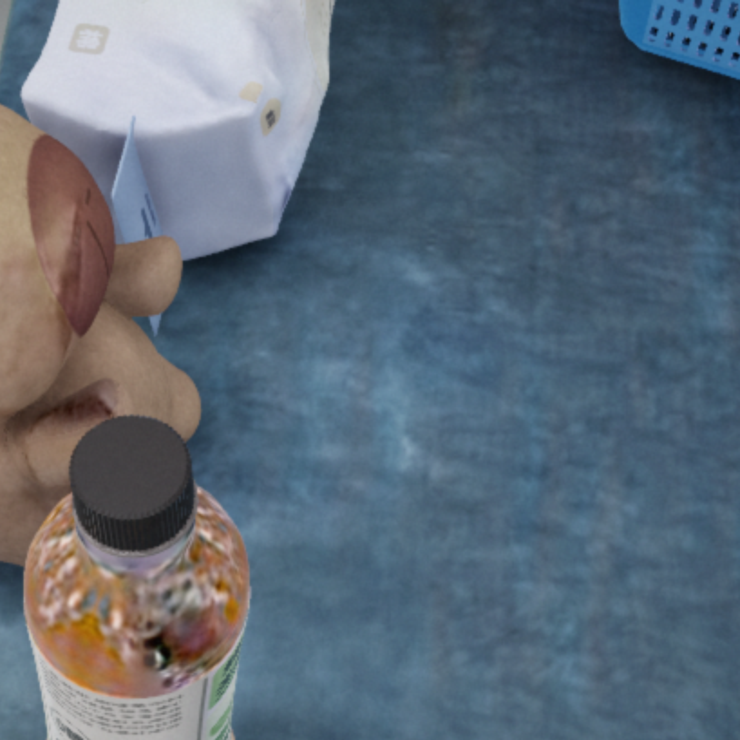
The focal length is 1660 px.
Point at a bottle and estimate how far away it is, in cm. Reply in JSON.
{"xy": [147, 612], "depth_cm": 43.2}
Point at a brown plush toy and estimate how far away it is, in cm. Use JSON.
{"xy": [4, 348], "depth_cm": 51.3}
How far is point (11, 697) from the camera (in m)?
0.607
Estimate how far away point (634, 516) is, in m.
0.639
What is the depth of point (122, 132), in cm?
60.5
